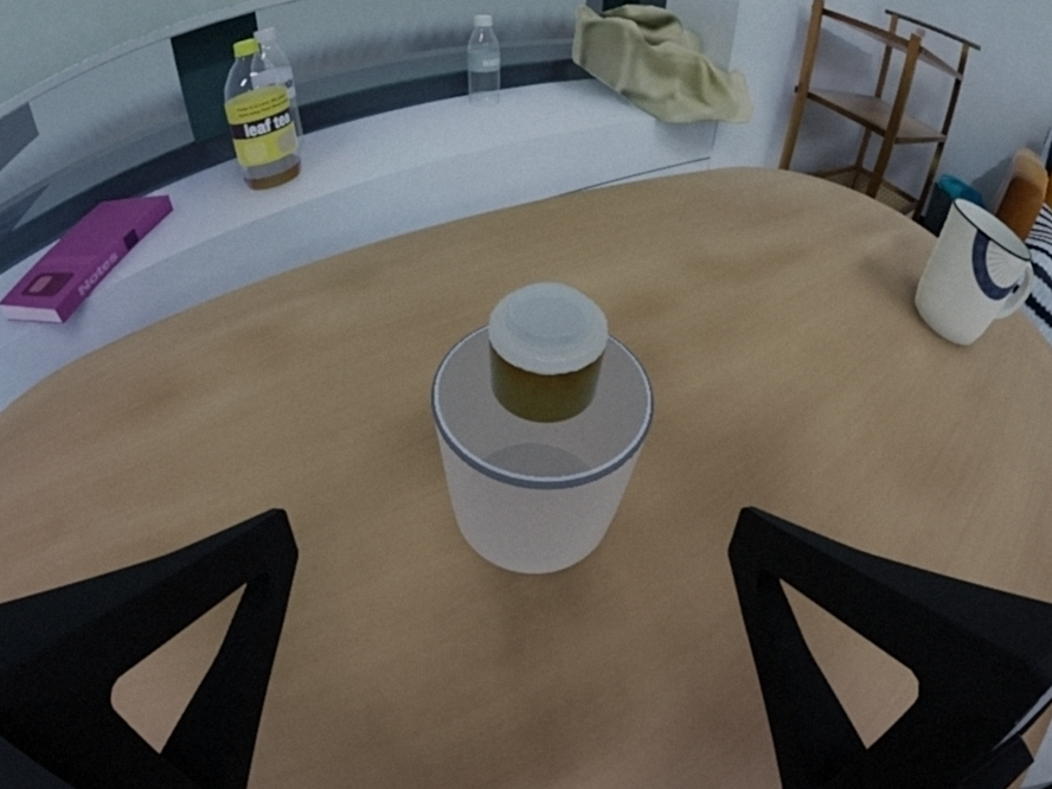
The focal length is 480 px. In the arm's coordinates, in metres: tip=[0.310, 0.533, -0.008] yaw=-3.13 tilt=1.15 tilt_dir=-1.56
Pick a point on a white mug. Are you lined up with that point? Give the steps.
White mug: pixel (976, 265)
Going straight down, the gripper lands at: (511, 632)
Error right in the picture ≈ 0.337 m
Error up in the picture ≈ 0.167 m
Picture right, in the arm's axes = (cos(yaw), sin(yaw)) = (cos(-3.13), sin(-3.13)) = (-1.000, -0.012)
Picture up, in the arm's axes = (-sin(yaw), cos(yaw)) = (0.012, -1.000)
Move = error right × picture right + error up × picture up = 0.337 × (-1.000, -0.012) + 0.167 × (0.012, -1.000) = (-0.335, -0.171) m
Target = tip + move = (0.310, 0.533) + (-0.335, -0.171) = (-0.025, 0.362) m
Distance to move = √((-0.335)² + (-0.171)²) = 0.376 m
Lined up (within 0.02 m)? 0.376 ≥ 0.02, so no
